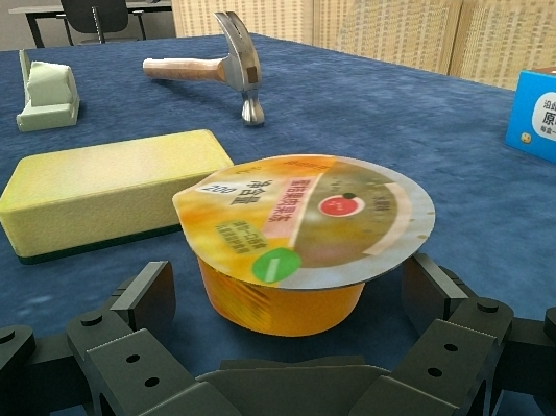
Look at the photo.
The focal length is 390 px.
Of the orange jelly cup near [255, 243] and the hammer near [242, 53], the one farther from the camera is the hammer.
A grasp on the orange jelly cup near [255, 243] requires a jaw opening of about 94 mm.
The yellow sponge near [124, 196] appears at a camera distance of 188 mm.
